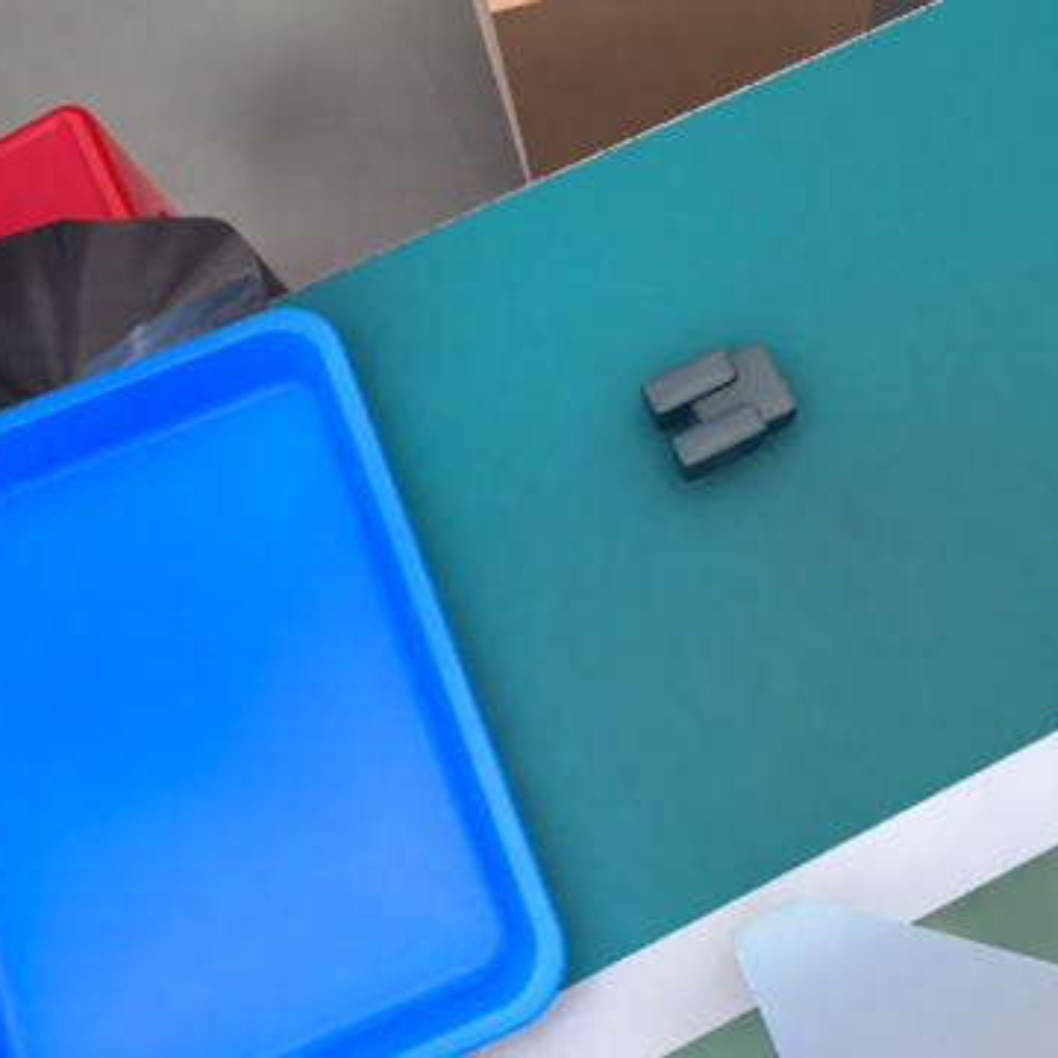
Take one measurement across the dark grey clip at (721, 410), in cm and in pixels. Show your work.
True span ≈ 5.0 cm
Edges: (695, 356), (744, 455)
Apparent span = √((744 - 695)² + (455 - 356)²) = 110 px
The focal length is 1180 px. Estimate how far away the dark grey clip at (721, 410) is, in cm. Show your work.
Distance from the camera = focal length × true span / apparent span = 1180 × 5.0 / 110 = 53.6 cm
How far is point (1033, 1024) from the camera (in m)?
0.120
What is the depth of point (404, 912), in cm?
49.8
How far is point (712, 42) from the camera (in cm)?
109.0
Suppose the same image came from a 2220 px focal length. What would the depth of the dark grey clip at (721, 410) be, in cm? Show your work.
Distance from the camera = focal length × true span / apparent span = 2220 × 5.0 / 110 = 100.9 cm
